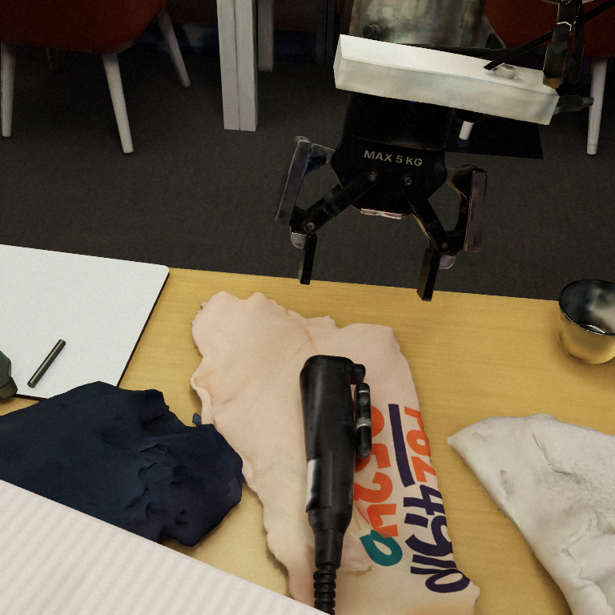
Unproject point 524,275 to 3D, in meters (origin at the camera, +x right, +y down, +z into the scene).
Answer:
(0.538, -0.079, 2.006)

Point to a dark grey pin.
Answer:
(57,349)

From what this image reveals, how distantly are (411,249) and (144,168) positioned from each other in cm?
81.0

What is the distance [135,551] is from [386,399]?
0.42 m

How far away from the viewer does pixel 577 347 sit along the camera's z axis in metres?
0.78

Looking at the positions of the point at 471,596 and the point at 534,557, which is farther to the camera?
the point at 534,557

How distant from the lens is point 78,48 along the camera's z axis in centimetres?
213.4

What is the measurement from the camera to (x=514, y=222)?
2.16 m

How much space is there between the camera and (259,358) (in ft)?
2.54

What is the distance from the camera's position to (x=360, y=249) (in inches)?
81.43

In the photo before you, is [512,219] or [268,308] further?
[512,219]

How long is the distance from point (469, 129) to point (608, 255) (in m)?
0.60

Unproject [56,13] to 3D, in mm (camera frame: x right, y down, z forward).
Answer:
(-633, -742, 2035)

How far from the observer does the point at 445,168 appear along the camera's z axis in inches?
22.82

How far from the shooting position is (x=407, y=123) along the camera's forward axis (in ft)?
1.77

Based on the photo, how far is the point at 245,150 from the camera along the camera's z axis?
2387 millimetres

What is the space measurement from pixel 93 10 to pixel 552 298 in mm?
1333

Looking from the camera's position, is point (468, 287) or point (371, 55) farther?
point (468, 287)

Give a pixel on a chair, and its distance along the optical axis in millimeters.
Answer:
[95,20], 2033 millimeters
